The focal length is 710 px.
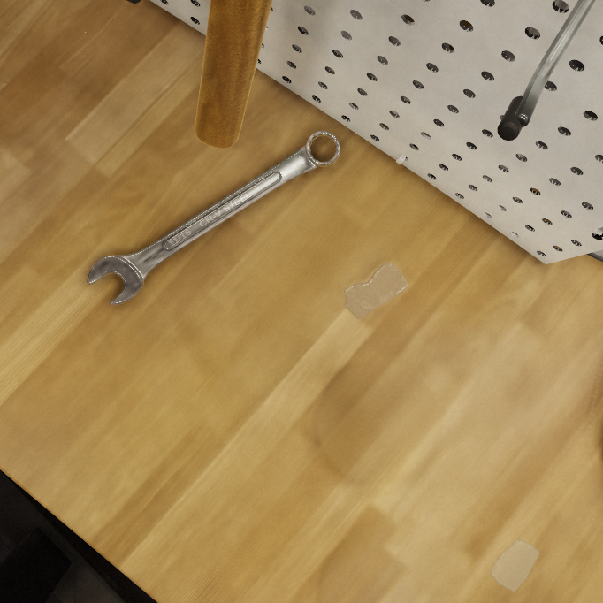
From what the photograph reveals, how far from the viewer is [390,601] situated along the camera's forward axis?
1.695 feet

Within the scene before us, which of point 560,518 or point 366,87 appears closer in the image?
point 366,87

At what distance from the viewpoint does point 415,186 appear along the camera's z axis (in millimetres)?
538

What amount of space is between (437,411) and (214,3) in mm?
330

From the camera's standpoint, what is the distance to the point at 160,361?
505mm

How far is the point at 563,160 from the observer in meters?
0.402

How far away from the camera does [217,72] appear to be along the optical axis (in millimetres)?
375

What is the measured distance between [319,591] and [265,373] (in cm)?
16.1

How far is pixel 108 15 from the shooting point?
515mm

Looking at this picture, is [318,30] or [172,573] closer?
[318,30]

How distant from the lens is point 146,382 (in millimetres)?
503

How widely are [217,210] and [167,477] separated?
0.191 m

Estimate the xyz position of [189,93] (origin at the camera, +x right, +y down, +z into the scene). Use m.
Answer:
(-0.081, -0.151, 0.520)

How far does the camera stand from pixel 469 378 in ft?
1.755

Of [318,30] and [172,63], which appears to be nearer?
[318,30]

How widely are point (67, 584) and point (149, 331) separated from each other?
2.597 feet

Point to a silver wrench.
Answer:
(170, 245)

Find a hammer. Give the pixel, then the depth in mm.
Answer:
[229, 24], 333 mm

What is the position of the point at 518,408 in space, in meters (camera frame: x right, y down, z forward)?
(0.165, 0.081, 0.539)
